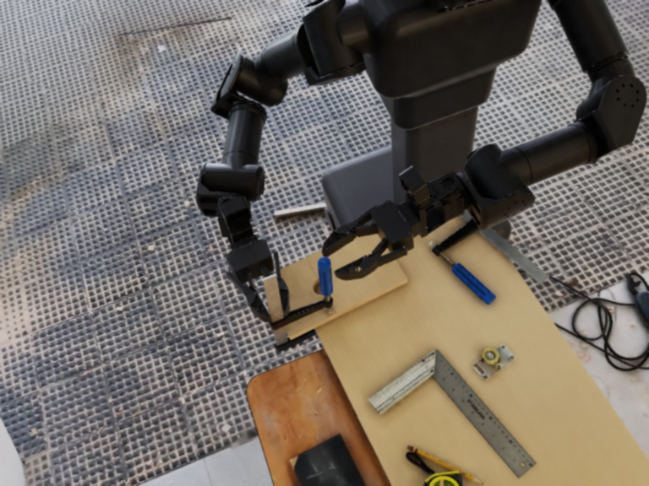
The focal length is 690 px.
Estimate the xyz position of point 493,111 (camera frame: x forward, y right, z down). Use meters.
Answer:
(2.602, 0.640, -0.499)

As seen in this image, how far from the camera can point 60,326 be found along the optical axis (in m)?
2.316

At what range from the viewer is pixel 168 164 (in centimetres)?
264.2

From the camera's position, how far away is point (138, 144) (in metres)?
2.719

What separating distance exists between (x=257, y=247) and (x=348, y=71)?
1.190ft

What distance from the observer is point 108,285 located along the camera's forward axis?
237.9cm

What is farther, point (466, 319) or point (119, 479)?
point (119, 479)

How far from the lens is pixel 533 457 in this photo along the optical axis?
1163mm

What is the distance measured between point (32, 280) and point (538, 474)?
1.908 meters

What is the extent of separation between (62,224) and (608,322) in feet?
6.305

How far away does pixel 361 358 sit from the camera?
1281 millimetres

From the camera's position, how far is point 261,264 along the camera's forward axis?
1.276 metres

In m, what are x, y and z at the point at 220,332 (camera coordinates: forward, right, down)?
(2.230, -0.337, 0.293)

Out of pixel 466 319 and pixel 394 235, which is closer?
pixel 394 235

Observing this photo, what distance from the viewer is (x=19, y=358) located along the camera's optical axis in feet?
7.440

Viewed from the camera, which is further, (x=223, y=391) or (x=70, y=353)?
(x=70, y=353)

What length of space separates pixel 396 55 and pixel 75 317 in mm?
1583
